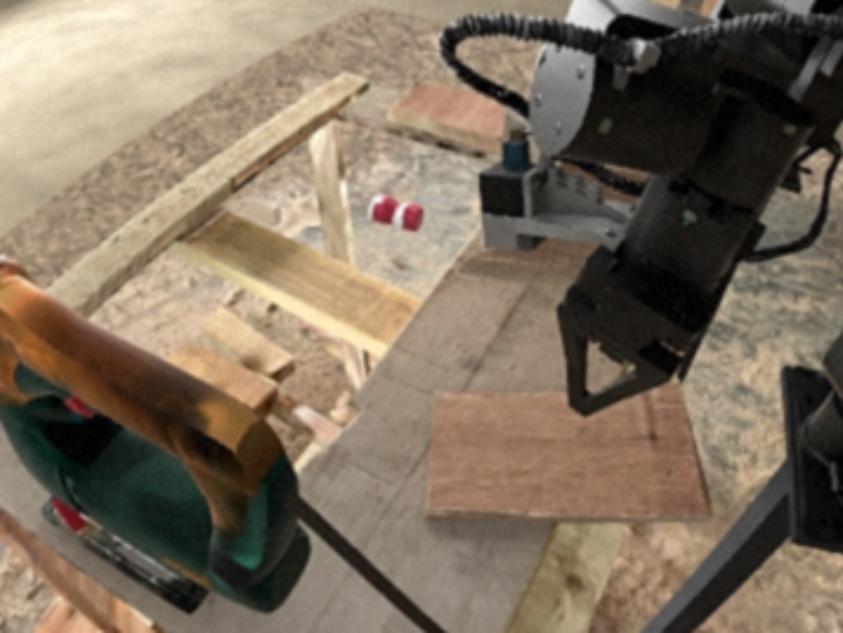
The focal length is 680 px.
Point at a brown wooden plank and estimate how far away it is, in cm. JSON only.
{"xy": [619, 475], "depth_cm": 48.9}
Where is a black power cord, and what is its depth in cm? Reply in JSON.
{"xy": [355, 563], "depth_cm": 28.7}
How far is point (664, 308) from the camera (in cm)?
31.8
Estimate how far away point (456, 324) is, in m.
0.591
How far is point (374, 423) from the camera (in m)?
0.510
